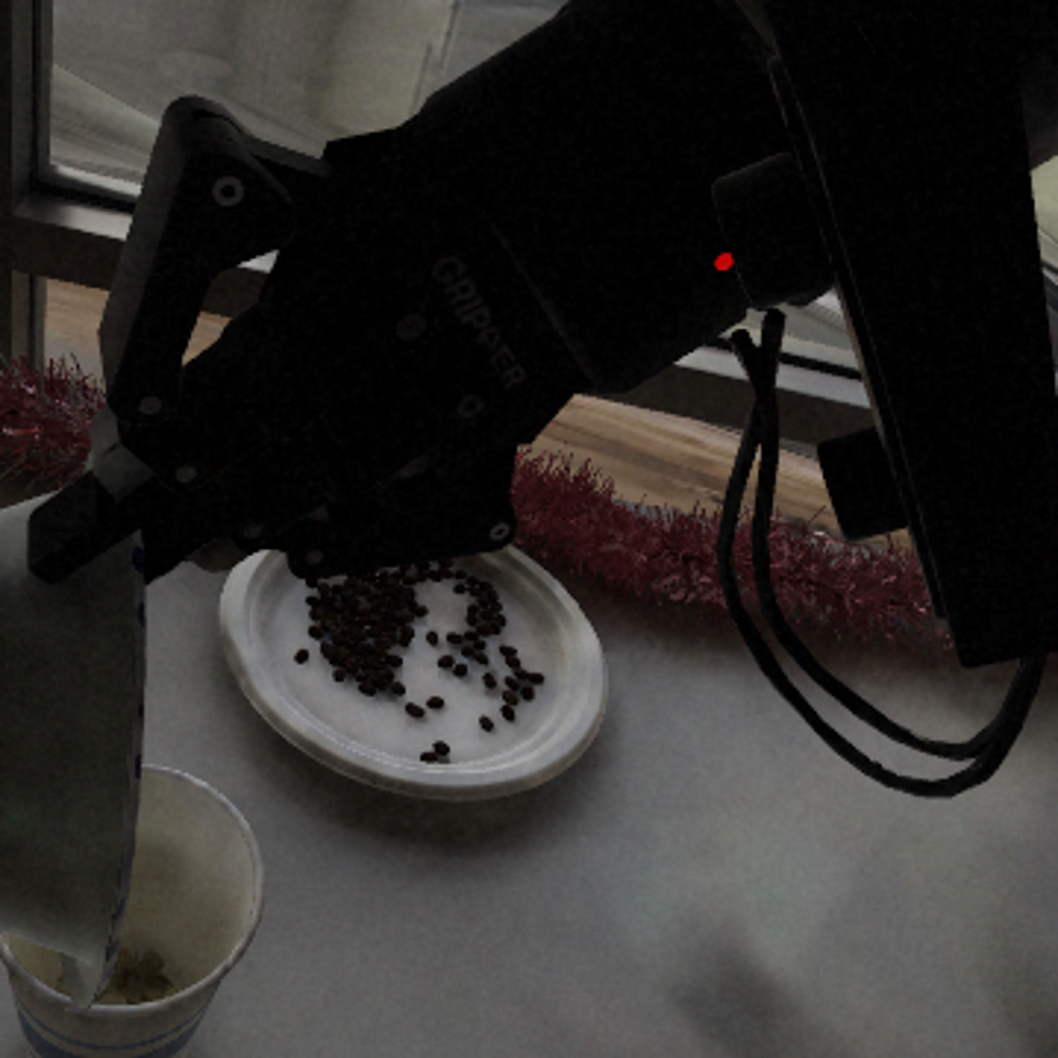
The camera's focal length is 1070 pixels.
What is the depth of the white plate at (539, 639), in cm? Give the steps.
Real size ≈ 21.1 cm
Edge pixels: (235, 679), (607, 670)
Size in the image = √((607 − 235)² + (679 − 670)²) = 372 px
Distance = focal length × real size / size in the image = 1070 × 21.1 / 372 = 60.7 cm
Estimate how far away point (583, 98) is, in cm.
19.1
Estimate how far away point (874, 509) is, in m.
0.19
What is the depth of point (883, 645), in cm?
73.0
